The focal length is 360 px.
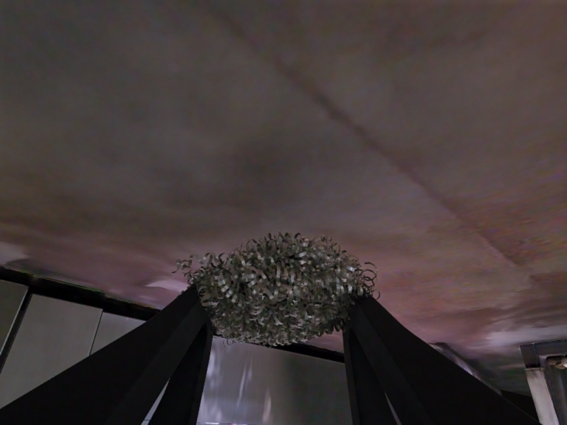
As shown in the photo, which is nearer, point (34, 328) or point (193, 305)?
point (193, 305)

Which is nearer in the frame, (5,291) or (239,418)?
(5,291)

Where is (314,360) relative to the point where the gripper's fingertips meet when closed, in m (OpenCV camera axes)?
(0.038, 0.146, 0.300)

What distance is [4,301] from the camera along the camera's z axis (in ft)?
0.76

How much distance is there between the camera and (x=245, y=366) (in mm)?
350

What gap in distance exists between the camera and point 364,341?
0.286ft

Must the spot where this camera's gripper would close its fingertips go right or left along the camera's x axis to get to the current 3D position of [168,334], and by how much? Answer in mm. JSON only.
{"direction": "left", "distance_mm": 22}

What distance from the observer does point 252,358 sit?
359mm

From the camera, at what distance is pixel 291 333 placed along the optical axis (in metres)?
0.10

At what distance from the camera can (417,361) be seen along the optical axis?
0.218 feet

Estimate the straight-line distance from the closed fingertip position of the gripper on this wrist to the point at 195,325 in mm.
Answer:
33

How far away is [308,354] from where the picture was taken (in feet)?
1.47

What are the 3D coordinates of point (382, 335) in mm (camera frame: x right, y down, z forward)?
(21, 26, 76)

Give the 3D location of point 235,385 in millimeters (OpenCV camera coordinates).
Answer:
(-45, 161, 335)

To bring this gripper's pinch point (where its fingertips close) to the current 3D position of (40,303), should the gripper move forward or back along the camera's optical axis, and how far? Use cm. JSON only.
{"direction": "forward", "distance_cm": 13.0}

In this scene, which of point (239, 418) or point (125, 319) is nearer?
point (125, 319)

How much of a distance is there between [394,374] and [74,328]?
0.26 metres

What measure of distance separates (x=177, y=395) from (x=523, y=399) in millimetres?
1034

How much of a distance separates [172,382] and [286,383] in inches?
12.30

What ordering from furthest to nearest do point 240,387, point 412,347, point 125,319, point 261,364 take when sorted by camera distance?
1. point 261,364
2. point 240,387
3. point 125,319
4. point 412,347

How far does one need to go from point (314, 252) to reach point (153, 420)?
59mm

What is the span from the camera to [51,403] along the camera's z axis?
2.06 inches

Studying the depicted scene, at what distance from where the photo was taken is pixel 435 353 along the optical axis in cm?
6.9

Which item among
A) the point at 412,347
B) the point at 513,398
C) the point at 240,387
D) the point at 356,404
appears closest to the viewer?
the point at 412,347

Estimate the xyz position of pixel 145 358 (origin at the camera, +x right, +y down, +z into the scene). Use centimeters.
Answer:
(-2.5, 2.6, 6.5)

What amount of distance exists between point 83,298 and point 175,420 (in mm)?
249
